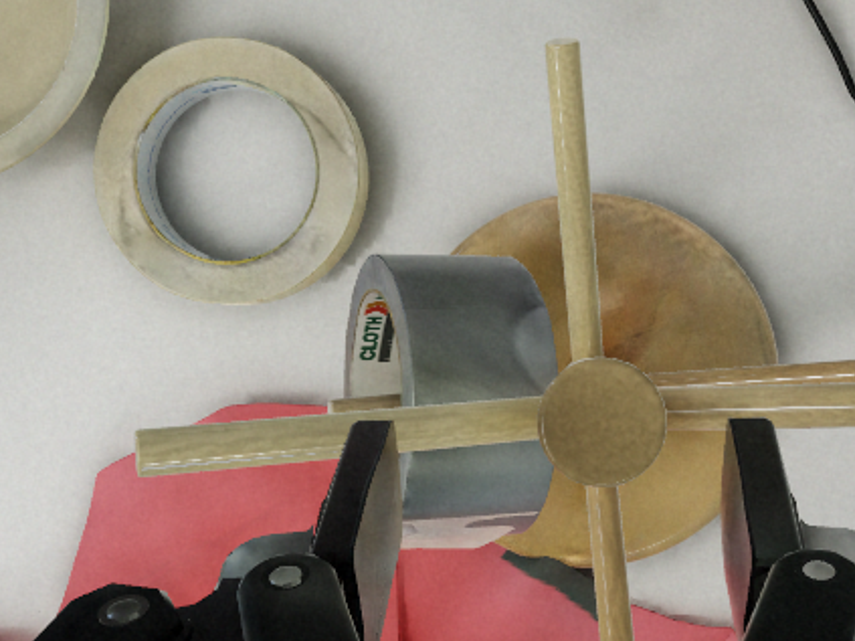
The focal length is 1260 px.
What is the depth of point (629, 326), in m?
0.555
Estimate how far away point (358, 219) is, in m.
0.563
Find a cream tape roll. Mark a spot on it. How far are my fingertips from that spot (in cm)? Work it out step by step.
Where the fingertips would meet: at (564, 463), depth ~ 20.3 cm
Cream tape roll: at (184, 276), depth ~ 54.8 cm
Forward = object depth - fingertip depth = 54.8 - 20.3 = 34.5 cm
Right of the fingertips ~ -17.1 cm
Down from the fingertips ~ -5.1 cm
Straight-line distance = sqrt(forward**2 + right**2 + down**2) = sqrt(34.5**2 + (-17.1)**2 + (-5.1)**2) = 38.8 cm
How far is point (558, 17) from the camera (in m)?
0.567
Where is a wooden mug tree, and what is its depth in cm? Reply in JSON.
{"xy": [643, 439], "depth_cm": 22.1}
